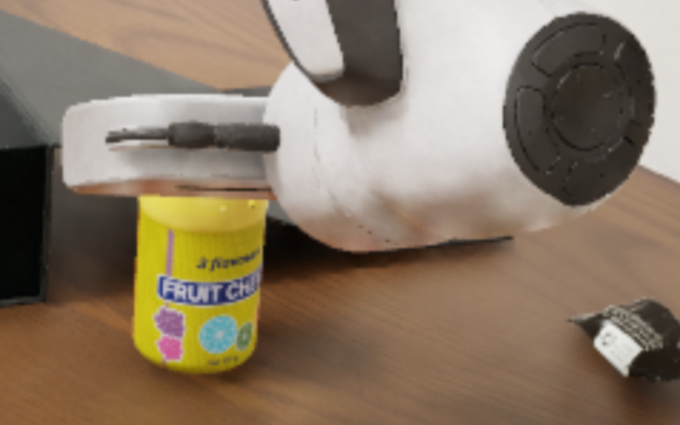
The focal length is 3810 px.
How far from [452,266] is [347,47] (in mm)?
454

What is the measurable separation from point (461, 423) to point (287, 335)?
0.109 metres

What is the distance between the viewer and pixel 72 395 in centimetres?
170.3

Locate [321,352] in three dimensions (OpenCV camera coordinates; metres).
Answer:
(-0.009, 0.065, 1.760)

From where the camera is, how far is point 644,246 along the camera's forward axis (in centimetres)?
189.0

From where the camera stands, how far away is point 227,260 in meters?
1.702

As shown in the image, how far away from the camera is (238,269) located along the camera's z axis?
1707 mm

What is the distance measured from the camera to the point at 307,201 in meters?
1.507

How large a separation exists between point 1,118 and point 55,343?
0.396 feet

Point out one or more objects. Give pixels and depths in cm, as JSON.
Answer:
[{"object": "small black wrapped snack", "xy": [630, 335], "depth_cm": 176.4}, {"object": "yellow round canister", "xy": [224, 255], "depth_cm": 170.0}]

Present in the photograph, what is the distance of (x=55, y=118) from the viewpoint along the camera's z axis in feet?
5.866

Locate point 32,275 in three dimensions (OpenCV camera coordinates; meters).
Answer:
(-0.143, 0.029, 1.778)

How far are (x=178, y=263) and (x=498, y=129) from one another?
13.77 inches

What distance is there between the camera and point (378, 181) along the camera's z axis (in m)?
1.455

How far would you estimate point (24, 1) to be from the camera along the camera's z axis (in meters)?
2.119
